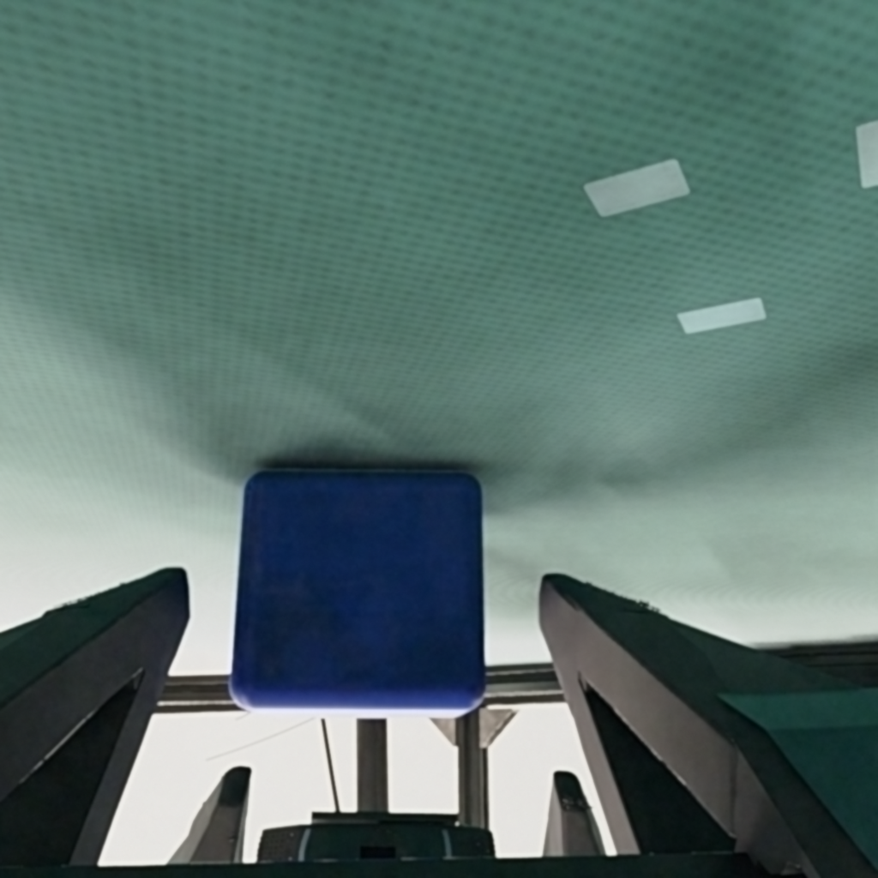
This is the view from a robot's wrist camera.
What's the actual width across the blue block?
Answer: roughly 1.6 inches
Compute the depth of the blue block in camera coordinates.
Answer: roughly 5.6 inches
